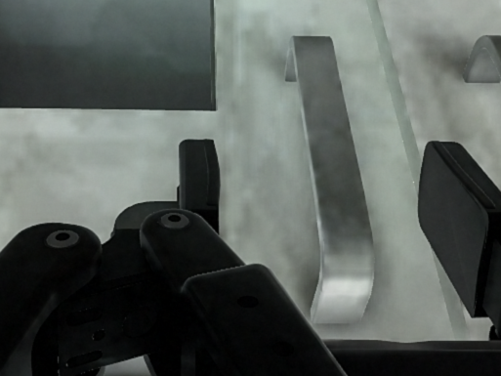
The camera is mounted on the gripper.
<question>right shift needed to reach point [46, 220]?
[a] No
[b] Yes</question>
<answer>[a]</answer>
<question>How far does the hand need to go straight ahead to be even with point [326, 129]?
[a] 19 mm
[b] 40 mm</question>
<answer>[b]</answer>
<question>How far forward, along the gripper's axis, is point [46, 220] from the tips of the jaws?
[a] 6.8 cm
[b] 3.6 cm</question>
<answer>[b]</answer>
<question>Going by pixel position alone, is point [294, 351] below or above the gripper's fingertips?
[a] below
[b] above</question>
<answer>[a]</answer>
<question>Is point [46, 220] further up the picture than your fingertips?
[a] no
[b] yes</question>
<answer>[a]</answer>
